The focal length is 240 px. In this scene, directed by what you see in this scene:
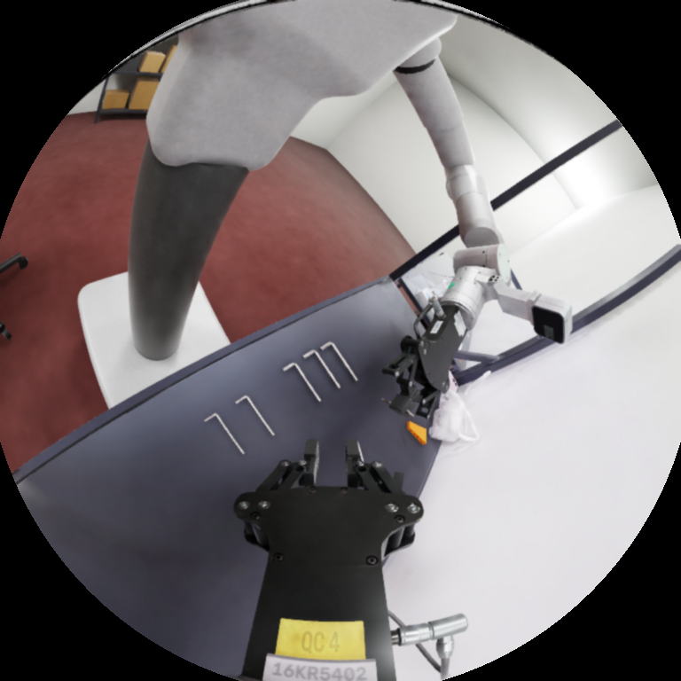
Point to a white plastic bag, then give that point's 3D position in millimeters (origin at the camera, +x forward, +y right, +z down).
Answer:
(454, 426), at (468, 246, 185)

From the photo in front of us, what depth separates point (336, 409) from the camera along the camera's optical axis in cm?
35.5

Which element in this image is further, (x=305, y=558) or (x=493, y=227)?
(x=493, y=227)

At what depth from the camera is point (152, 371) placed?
572 mm

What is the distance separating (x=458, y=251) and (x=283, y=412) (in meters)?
0.35

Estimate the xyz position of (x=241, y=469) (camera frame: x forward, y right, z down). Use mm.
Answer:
(228, -109, 142)

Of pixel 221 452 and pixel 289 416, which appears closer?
pixel 221 452

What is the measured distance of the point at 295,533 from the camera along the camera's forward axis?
7.9 centimetres

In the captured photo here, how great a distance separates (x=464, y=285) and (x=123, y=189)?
6.010 ft

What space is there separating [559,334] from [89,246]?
1598mm

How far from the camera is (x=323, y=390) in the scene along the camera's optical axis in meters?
0.35

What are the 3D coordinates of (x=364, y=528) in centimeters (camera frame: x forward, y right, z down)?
(8.2, 1.0, 8.0)

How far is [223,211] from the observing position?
30.2 cm

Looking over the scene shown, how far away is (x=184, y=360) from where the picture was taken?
0.66m

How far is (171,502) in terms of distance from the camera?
0.531 feet

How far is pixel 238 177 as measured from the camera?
10.14 inches

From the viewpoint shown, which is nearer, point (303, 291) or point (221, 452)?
point (221, 452)

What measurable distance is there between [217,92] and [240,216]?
62.51 inches
